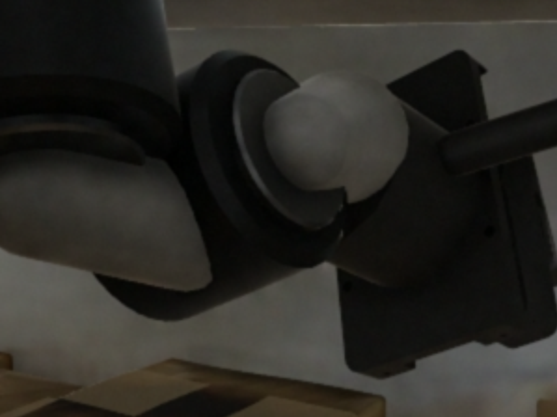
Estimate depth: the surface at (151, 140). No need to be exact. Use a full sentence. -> The camera is separated from the surface at (151, 140) by 23 cm.
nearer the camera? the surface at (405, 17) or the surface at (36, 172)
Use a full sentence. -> Between the surface at (405, 17) and the surface at (36, 172), the one more in the foreground is the surface at (36, 172).
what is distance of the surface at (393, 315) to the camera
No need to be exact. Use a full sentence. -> The photo places the surface at (393, 315) at a depth of 34 cm.
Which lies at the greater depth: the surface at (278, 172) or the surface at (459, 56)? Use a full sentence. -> Given the surface at (278, 172) and the surface at (459, 56), the farther one from the lens is the surface at (459, 56).
